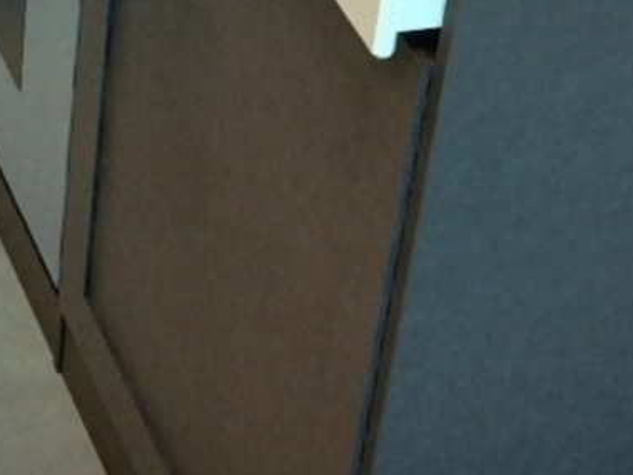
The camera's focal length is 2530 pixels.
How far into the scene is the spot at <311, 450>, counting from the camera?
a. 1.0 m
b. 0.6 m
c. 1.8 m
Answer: a
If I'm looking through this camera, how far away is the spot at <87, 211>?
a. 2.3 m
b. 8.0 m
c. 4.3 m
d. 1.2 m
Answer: d
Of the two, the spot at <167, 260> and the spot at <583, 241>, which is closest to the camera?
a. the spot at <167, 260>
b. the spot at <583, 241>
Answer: b
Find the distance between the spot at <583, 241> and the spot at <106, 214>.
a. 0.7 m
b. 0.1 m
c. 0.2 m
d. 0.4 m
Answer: d
